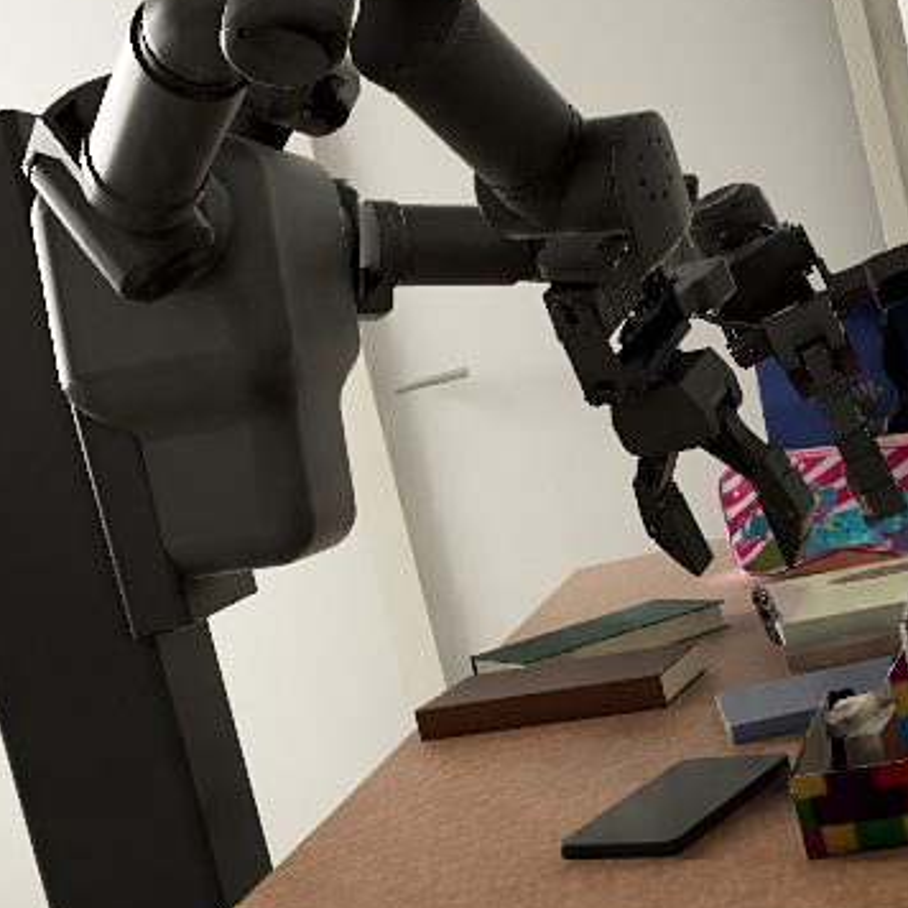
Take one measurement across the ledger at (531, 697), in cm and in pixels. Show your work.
True span ≈ 21.9 cm
Edges: (416, 715), (705, 670)
Span in pixels = √((705 - 416)² + (715 - 670)²) = 292 px
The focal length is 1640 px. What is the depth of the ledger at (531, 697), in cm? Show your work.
Distance from the camera = focal length · true span / span in pixels = 1640 · 21.9 / 292 = 123.0 cm
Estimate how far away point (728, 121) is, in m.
2.432
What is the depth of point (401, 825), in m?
1.011
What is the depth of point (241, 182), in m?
1.334
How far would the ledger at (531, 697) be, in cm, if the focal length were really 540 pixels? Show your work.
Distance from the camera = focal length · true span / span in pixels = 540 · 21.9 / 292 = 40.5 cm
